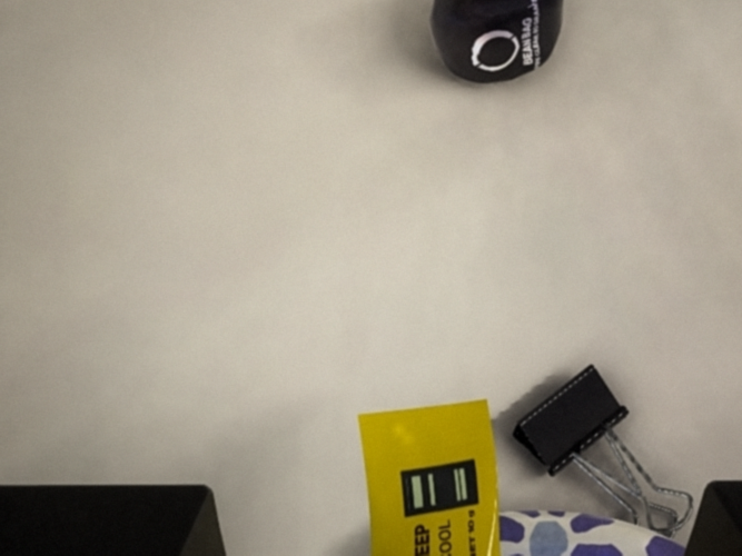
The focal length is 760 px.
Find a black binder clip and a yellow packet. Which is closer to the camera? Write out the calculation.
Black binder clip: at (590, 404), depth ≈ 24.5 cm
Yellow packet: at (452, 475), depth ≈ 16.6 cm
Depths: 16.6 < 24.5
Closer to the camera: yellow packet
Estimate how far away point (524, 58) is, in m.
0.32
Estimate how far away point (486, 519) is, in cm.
16.1
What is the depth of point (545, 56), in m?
0.32
